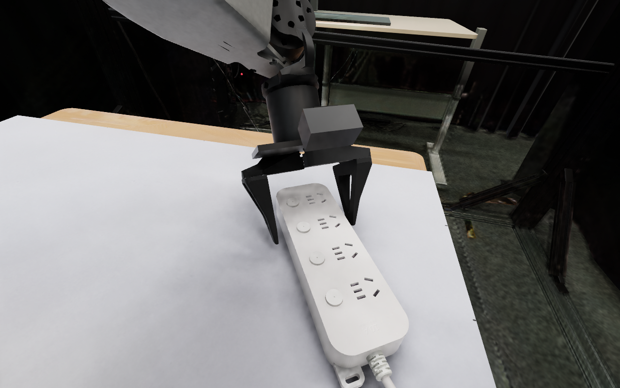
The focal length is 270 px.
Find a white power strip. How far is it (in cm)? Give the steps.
Location: (317, 232)
Edge pixels: (313, 183), (381, 378)
Span in the image = √((381 - 313)² + (378 - 183)²) = 207 px
Physical span ≈ 21.2 cm
Depth = focal length × physical span / span in the image = 270 × 21.2 / 207 = 27.7 cm
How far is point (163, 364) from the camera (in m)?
0.208
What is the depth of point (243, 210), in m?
0.346
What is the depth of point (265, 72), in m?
0.281
